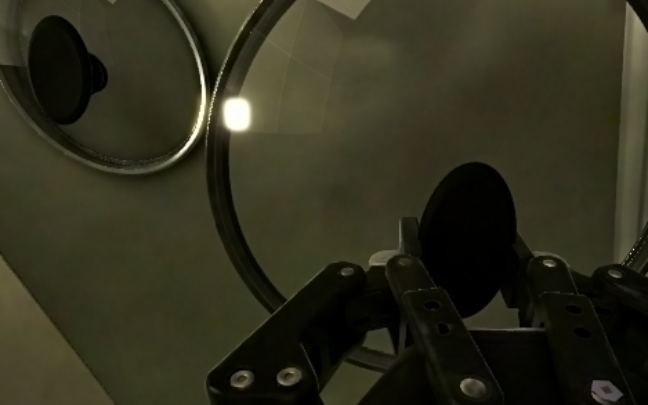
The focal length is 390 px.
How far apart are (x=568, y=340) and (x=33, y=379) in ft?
1.561

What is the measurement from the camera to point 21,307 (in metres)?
0.411

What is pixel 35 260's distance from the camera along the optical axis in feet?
1.338

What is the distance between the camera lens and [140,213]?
1.228 ft

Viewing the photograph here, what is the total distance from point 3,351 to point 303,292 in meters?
0.402

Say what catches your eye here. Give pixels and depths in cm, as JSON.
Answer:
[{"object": "glass lid", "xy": [69, 46], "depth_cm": 27.5}]

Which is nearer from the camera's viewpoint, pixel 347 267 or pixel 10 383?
pixel 347 267

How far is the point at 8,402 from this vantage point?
373mm

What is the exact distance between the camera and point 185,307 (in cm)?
40.6

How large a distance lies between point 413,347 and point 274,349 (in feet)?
0.112

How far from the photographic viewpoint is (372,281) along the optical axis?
4.83 inches

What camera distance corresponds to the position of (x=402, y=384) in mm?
79

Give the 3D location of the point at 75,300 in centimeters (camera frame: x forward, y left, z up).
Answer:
(42.0, 23.8, -10.2)

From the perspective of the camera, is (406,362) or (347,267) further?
(347,267)

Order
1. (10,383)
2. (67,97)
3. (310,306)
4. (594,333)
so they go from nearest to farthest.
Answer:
(594,333) → (310,306) → (67,97) → (10,383)

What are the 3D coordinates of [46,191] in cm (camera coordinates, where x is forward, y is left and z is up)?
(37.9, 22.9, 0.3)

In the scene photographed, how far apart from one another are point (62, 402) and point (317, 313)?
0.440 metres

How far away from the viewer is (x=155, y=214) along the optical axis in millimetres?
373
